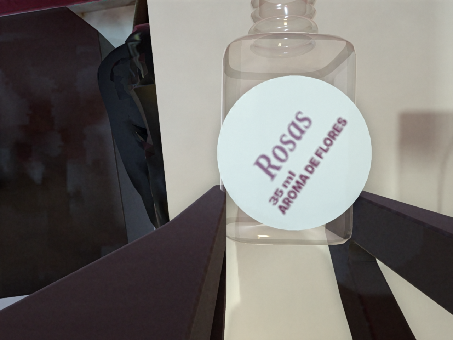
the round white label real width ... 30 mm
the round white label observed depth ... 60 mm
